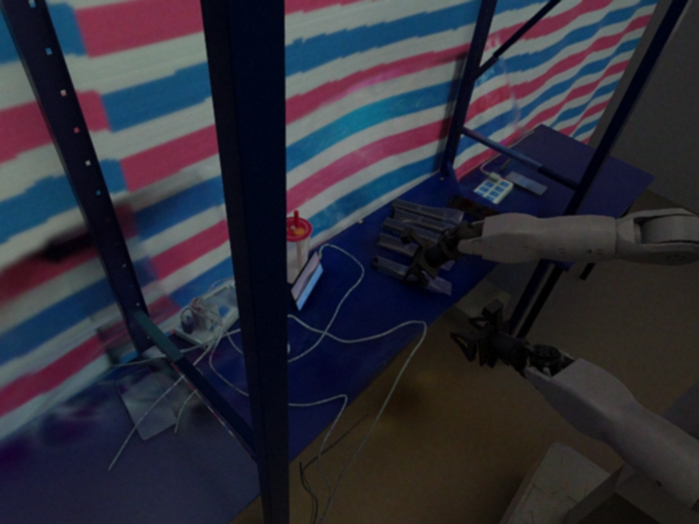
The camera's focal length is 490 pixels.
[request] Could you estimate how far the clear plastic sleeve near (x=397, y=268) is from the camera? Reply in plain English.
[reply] The z-distance from the camera to the clear plastic sleeve near (x=397, y=268) is 1.36 m.
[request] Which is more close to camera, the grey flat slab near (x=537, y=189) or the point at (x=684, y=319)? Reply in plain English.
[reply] Looking at the grey flat slab near (x=537, y=189) and the point at (x=684, y=319), the camera sits closer to the grey flat slab near (x=537, y=189).
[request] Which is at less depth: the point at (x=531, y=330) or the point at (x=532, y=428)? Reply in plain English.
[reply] Between the point at (x=531, y=330) and the point at (x=532, y=428), the one that comes first in depth is the point at (x=532, y=428).
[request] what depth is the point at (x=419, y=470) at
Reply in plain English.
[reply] Measured from the camera, the point at (x=419, y=470) is 1.75 m away.
